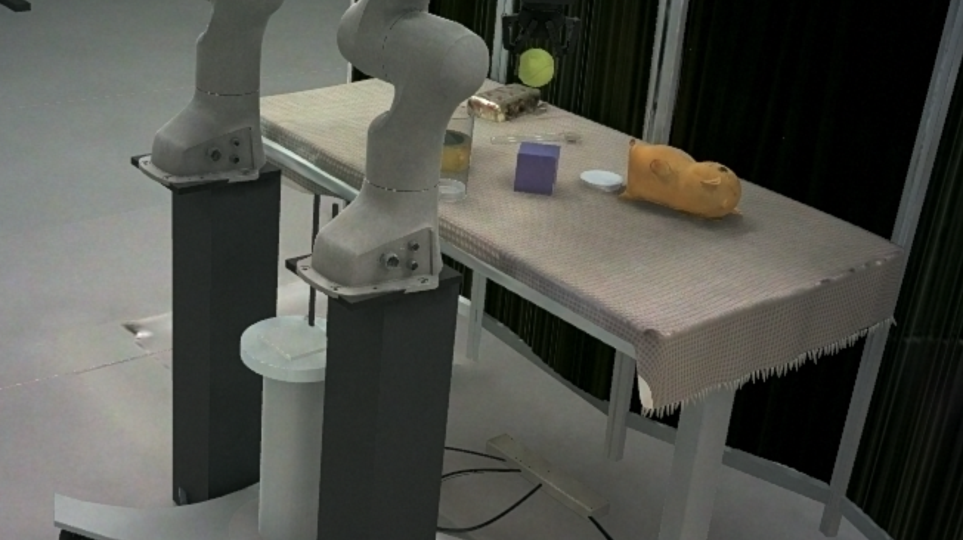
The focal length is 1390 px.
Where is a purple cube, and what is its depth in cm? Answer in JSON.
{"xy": [536, 179], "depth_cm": 240.8}
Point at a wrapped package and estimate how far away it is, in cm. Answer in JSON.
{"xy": [505, 101], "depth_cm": 277.3}
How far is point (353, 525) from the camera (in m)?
2.209
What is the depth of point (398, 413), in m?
2.112
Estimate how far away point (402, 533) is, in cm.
222.4
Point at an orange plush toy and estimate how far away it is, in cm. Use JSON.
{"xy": [691, 195], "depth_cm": 232.7}
